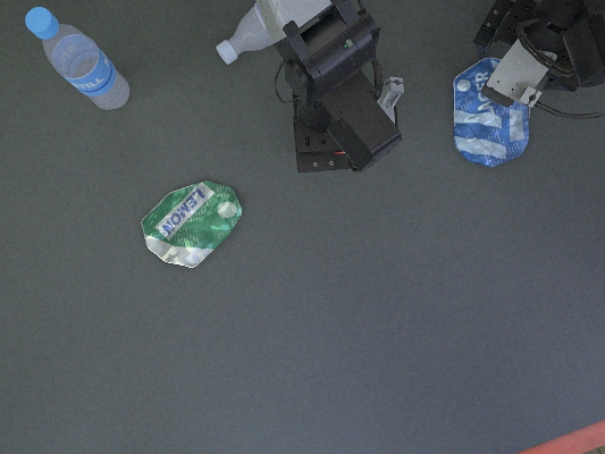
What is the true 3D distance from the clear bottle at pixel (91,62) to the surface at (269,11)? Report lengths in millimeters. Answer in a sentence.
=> A straight line from the clear bottle at pixel (91,62) to the surface at (269,11) would be 310 millimeters long.
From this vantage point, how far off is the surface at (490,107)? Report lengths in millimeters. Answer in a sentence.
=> The distance between the lens and the surface at (490,107) is 711 millimeters.
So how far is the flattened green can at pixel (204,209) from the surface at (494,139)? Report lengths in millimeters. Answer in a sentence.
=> The straight-line distance between the flattened green can at pixel (204,209) and the surface at (494,139) is 426 millimeters.
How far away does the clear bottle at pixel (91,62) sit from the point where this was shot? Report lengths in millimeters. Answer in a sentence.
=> The camera is separated from the clear bottle at pixel (91,62) by 620 millimeters.
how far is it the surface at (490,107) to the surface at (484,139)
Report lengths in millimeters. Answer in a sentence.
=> The real-world distance between the surface at (490,107) and the surface at (484,139) is approximately 46 millimeters.
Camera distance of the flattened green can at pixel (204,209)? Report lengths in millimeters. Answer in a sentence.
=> Seen from the camera, the flattened green can at pixel (204,209) lies at a depth of 707 millimeters.
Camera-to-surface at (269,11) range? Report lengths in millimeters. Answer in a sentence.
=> The surface at (269,11) appears at a camera distance of 423 millimeters.
